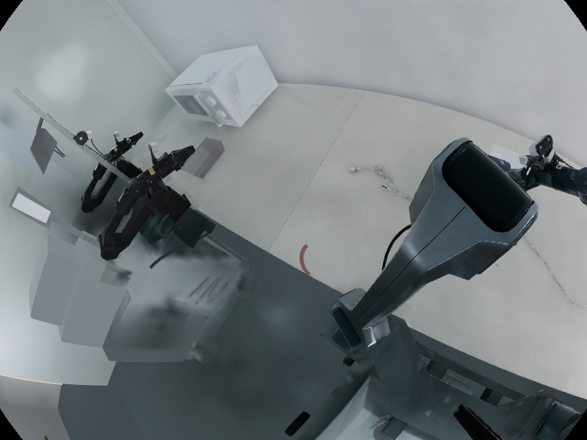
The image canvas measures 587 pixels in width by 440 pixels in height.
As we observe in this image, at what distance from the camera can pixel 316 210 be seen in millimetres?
666

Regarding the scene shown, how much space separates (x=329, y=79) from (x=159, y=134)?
1.067 metres

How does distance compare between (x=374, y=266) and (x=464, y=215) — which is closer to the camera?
(x=464, y=215)

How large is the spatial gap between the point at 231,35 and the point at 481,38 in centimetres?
97.0

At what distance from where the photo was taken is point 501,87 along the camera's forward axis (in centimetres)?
43.9

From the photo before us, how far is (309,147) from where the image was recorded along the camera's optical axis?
773 millimetres

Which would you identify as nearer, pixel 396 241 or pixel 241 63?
pixel 396 241

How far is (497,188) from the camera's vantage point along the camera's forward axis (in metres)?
0.133

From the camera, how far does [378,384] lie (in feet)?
2.162

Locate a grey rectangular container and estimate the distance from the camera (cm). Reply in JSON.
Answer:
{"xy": [207, 147], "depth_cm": 90.6}

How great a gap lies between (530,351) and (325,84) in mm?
1134

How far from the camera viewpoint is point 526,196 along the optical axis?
12.3cm

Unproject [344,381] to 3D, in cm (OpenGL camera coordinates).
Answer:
(20.3, -64.5, -79.6)

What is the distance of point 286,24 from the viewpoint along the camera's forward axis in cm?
67.5

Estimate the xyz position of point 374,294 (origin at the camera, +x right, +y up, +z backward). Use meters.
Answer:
(0.089, -0.082, -0.246)

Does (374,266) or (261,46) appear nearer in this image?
(374,266)

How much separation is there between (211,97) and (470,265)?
91.9 cm

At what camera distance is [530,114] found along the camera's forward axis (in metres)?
0.425
